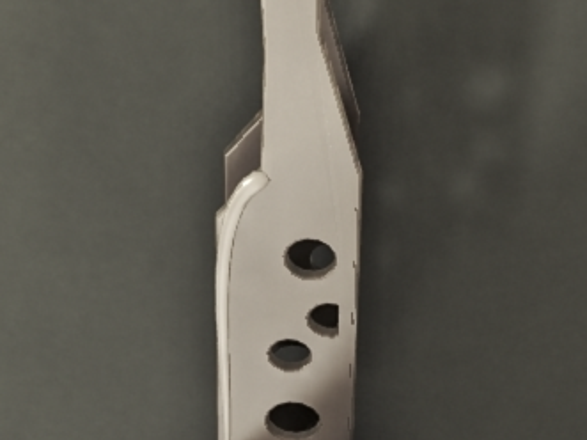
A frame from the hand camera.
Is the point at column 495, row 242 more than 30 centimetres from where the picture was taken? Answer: no
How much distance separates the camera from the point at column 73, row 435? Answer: 12.7 centimetres
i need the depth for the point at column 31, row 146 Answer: 10.9 centimetres
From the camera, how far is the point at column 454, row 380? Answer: 12.2 centimetres
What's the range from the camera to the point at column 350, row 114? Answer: 9.2 centimetres
